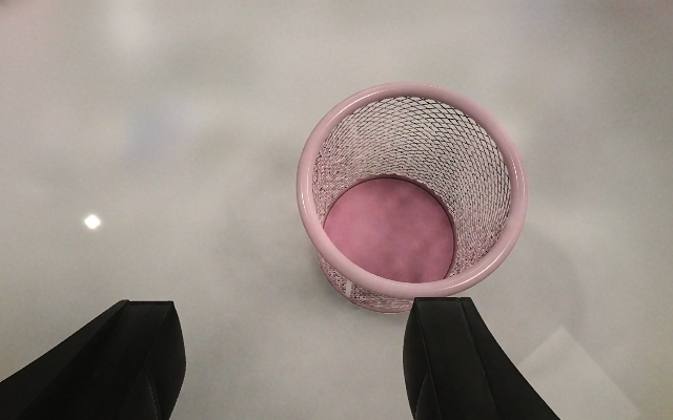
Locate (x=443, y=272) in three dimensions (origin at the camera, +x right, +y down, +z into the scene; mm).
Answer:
(58, 34, 274)

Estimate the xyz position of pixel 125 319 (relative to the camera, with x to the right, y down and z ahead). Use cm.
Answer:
(-4.4, 2.3, 10.5)

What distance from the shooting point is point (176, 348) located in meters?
0.105

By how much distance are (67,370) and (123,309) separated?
0.080 feet

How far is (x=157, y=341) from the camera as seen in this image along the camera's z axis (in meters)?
0.099

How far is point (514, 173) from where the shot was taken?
0.627 feet

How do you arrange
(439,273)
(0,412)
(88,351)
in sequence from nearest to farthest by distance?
(0,412) → (88,351) → (439,273)

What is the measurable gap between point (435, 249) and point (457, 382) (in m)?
0.193

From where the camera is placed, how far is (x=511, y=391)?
85 mm

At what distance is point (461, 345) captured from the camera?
97 millimetres

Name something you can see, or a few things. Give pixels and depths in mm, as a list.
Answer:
- pink pen holder [390,250]: 278 mm

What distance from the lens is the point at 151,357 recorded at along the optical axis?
9.5 centimetres

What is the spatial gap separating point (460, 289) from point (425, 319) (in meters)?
0.079

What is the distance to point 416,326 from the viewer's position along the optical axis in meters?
0.104

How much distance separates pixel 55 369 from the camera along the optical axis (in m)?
0.083

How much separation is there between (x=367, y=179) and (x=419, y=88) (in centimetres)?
9.3

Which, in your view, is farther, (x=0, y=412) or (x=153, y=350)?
(x=153, y=350)

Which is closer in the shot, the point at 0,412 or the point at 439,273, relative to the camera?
the point at 0,412
